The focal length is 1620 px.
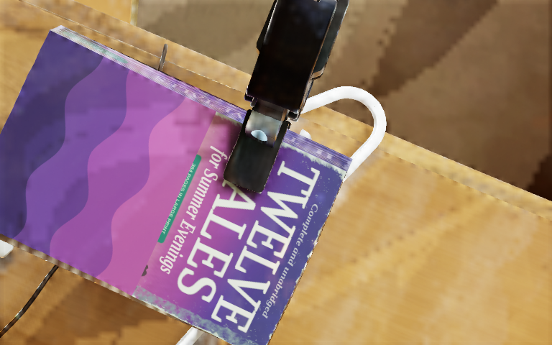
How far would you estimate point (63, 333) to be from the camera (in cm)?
91.2

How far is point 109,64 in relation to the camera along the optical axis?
81.8 centimetres

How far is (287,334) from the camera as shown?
3.011 ft

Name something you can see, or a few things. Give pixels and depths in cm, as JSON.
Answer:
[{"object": "white plastic hanger", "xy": [324, 100], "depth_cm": 94.5}]

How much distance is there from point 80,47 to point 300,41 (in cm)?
12.1

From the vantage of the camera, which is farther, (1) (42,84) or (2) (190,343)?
(2) (190,343)

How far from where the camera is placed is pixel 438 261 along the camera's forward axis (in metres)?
0.932

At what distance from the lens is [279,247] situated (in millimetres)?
818

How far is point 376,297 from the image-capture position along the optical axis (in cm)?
92.5

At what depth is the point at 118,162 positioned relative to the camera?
2.682 feet

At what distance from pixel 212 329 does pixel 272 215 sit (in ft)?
0.212

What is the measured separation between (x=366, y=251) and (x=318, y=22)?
207 mm

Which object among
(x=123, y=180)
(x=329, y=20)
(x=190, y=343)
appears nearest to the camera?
(x=329, y=20)

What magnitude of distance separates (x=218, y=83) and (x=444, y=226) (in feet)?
0.513

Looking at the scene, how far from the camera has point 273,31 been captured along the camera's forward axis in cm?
76.9

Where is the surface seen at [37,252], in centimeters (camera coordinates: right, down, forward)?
(-12.0, 4.0, 81.7)

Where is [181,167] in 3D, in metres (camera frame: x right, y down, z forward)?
(-0.048, -0.002, 0.818)

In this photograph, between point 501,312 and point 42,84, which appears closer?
point 42,84
